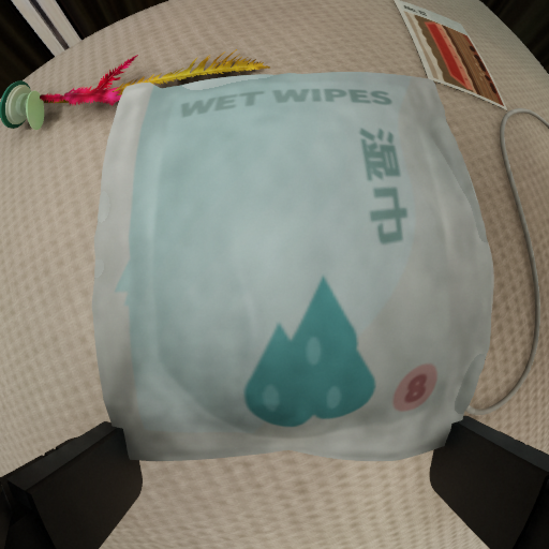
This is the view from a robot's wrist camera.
- How far ahead along the tool axis is the colourful toy at column 20, row 109 from the TCP?
- 35 millimeters
- To have my jaws aim straight at the colourful toy at column 20, row 109, which way in my camera view: up or down?
- up
- Is the illustrated card still farther away than 30 millimeters along the line the tool tip is pointing? True or false?
- true
- Is the illustrated card right of the gripper or left of it?
- right
- Left or right of the gripper: the colourful toy at column 20, row 109?
- left
- fingertips to the charging cable under 200 millimeters? True or false?
- true
